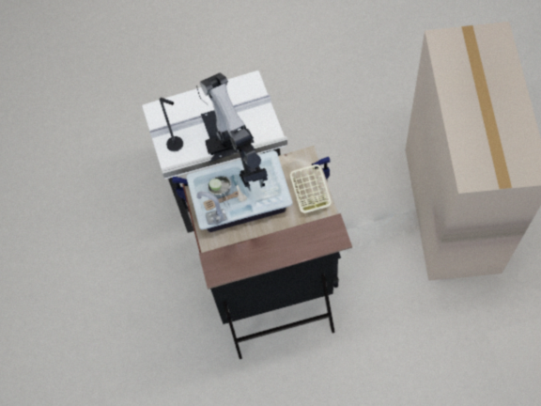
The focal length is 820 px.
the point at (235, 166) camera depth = 347 cm
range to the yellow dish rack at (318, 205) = 345 cm
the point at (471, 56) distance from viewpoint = 344 cm
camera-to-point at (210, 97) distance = 327 cm
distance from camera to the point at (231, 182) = 350 cm
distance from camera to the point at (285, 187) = 341 cm
